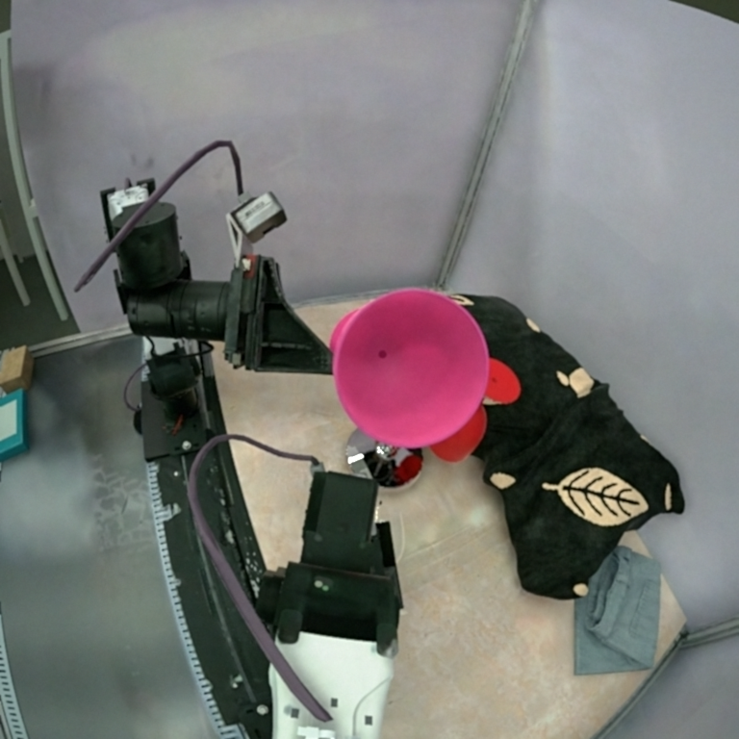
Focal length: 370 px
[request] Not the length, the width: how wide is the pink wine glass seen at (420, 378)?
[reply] 8.5 cm
